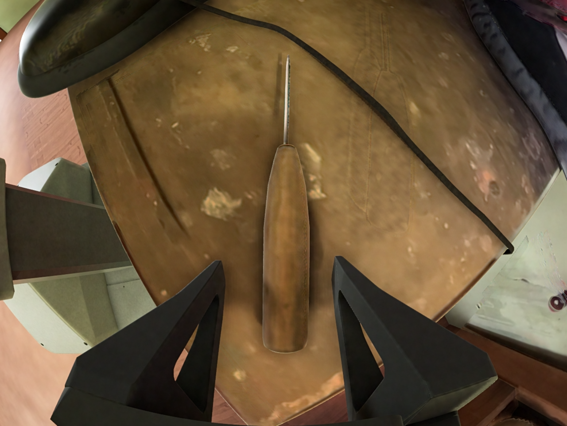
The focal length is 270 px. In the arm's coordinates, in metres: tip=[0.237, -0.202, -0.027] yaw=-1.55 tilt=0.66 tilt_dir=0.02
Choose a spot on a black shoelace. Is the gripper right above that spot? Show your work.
Black shoelace: pixel (262, 24)
Where the gripper would land: (278, 267)
Error right in the picture ~ -0.010 m
Error up in the picture ~ 0.145 m
Picture right, in the arm's axes = (cos(yaw), sin(yaw)) = (cos(-1.55), sin(-1.55)) = (0.021, -1.000)
Picture up, in the arm's axes = (-sin(yaw), cos(yaw)) = (1.000, 0.021)
Move = error right * picture right + error up * picture up = -0.010 * (0.021, -1.000) + 0.145 * (1.000, 0.021) = (0.145, 0.013) m
Goal = tip + move = (0.237, -0.202) + (0.145, 0.013) = (0.382, -0.189) m
Distance to move = sqrt(0.145**2 + 0.013**2) = 0.146 m
Lined up (within 0.02 m)? 0.146 >= 0.02, so no
